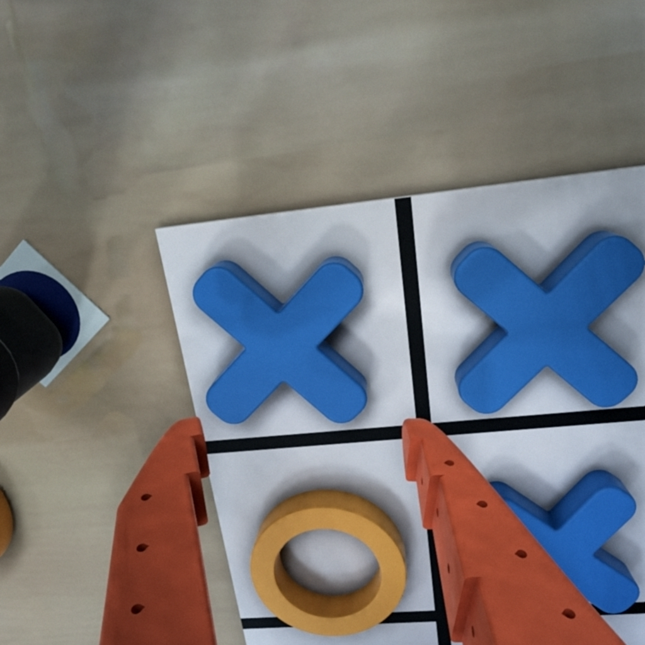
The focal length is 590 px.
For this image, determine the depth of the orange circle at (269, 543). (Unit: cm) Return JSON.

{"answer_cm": 15.4}

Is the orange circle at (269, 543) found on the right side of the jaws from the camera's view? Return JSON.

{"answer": false}

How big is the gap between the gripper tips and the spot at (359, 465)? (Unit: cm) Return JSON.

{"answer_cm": 4.0}

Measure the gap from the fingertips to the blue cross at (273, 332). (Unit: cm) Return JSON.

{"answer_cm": 2.7}

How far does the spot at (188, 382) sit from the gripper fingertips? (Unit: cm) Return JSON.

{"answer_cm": 4.8}

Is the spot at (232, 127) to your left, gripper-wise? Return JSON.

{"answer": true}

